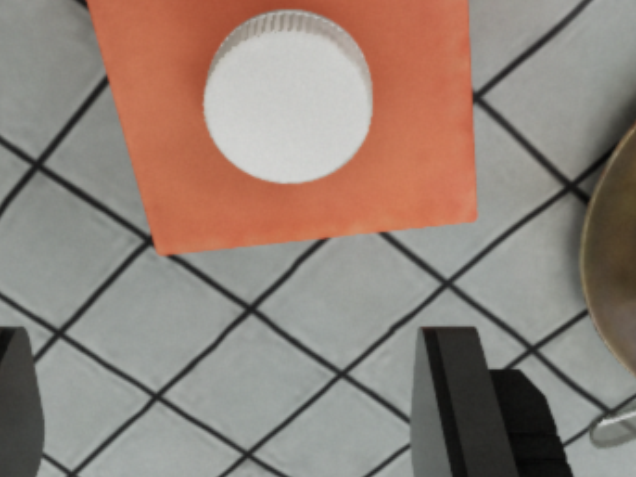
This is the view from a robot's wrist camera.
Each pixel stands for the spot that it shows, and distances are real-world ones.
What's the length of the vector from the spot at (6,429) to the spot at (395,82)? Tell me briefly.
~9.4cm
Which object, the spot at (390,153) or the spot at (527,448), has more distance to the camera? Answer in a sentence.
It would be the spot at (390,153).
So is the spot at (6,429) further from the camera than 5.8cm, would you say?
yes
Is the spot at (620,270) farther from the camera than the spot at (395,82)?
yes
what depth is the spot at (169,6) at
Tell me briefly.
Approximately 16.3cm.
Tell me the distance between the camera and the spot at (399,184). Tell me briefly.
Maybe 18.2cm.
